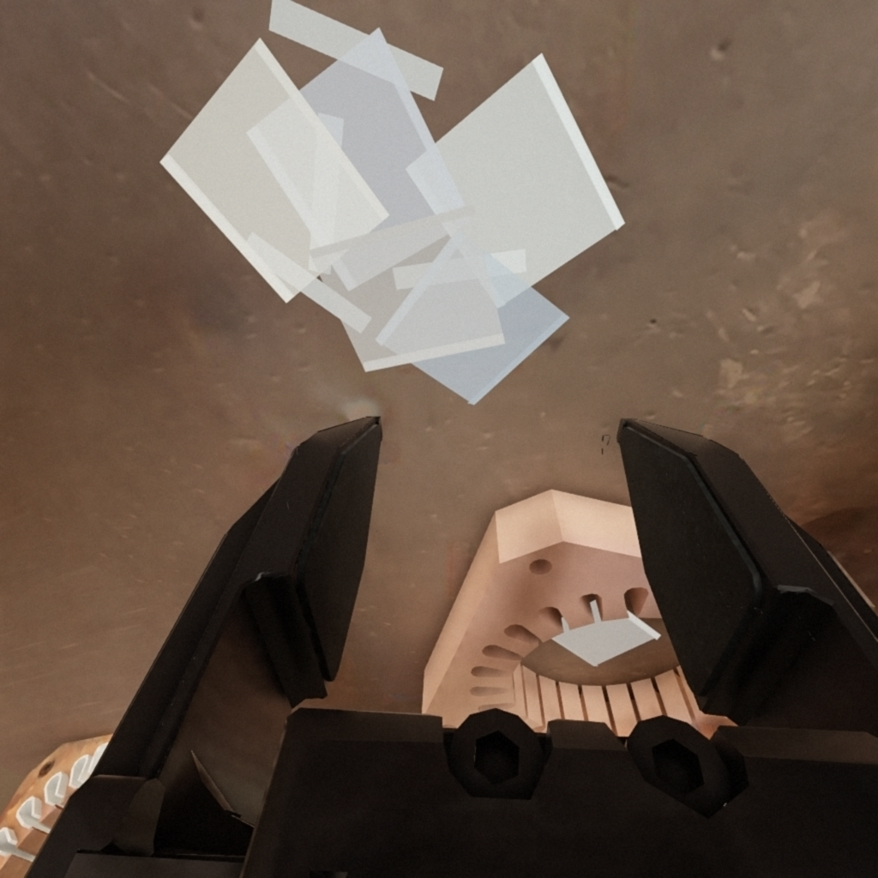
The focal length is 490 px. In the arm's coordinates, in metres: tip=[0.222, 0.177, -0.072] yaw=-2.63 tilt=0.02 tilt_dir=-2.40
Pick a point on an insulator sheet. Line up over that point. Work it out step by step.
Insulator sheet: at (429, 301)
Going straight down, the gripper lands at: (492, 374)
Gap right in the image ≈ -0.015 m
Gap up in the image ≈ 0.022 m
Image right, in the arm's axes = (cos(yaw), sin(yaw)) = (cos(-2.63), sin(-2.63)) = (-0.872, -0.490)
Image up, in the arm's axes = (-sin(yaw), cos(yaw)) = (0.490, -0.872)
Move = gap right * image right + gap up * image up = -0.015 * (-0.872, -0.490) + 0.022 * (0.490, -0.872) = (0.024, -0.012) m
Target = tip + move = (0.222, 0.177) + (0.024, -0.012) = (0.246, 0.165) m
Length of the move = sqrt(0.024^2 + (-0.012)^2) = 0.027 m
Already lined up (within 0.02 m)? 0.027 >= 0.02, so no
